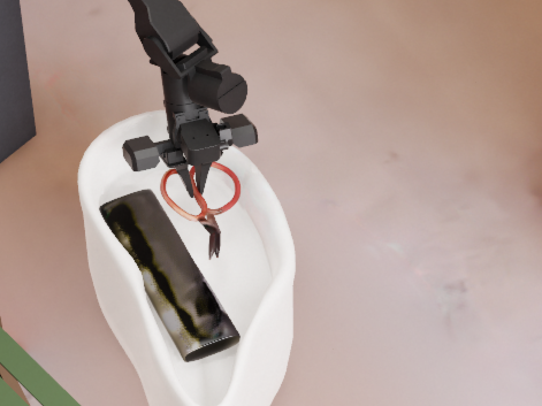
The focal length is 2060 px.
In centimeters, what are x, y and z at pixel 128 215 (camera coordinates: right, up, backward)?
(-20.6, -1.8, -297.4)

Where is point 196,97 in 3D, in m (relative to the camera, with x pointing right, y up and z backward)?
(-0.103, 0.145, -2.827)

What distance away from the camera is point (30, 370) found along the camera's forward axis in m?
2.644

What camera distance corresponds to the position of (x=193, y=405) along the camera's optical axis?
264.1 cm

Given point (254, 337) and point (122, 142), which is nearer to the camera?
point (254, 337)

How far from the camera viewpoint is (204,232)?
9.828 ft

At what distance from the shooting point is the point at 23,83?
3.327 metres

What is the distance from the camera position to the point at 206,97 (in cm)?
281.0

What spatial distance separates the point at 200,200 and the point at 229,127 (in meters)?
0.139

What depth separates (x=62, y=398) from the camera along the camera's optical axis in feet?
8.562

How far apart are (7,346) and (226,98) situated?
0.453m

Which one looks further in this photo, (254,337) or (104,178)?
(104,178)

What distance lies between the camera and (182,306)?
2.839 m

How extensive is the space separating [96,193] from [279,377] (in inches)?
14.98

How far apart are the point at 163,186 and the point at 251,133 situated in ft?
0.505

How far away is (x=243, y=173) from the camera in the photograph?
299.5cm

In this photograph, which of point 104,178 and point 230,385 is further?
point 104,178
